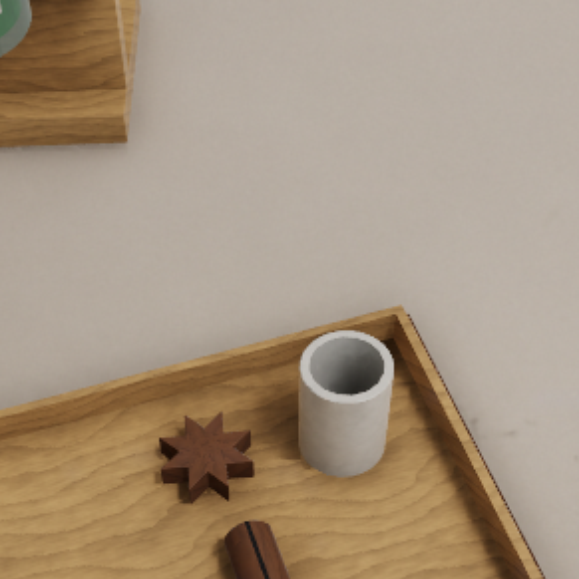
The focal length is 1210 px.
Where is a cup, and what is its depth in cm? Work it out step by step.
Position in the image: (345, 375)
Opposite edges: (346, 330), (346, 477)
Span in the image = 477 - 330 = 147 px
True span ≈ 4.1 cm
Distance from the camera = focal length × true span / span in the image = 1210 × 4.1 / 147 = 33.7 cm
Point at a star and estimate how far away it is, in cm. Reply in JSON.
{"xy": [199, 468], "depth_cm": 33.1}
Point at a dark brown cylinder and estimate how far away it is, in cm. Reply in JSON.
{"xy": [271, 574], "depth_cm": 30.5}
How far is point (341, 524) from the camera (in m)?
0.326
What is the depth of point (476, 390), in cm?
35.2
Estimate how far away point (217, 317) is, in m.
0.377
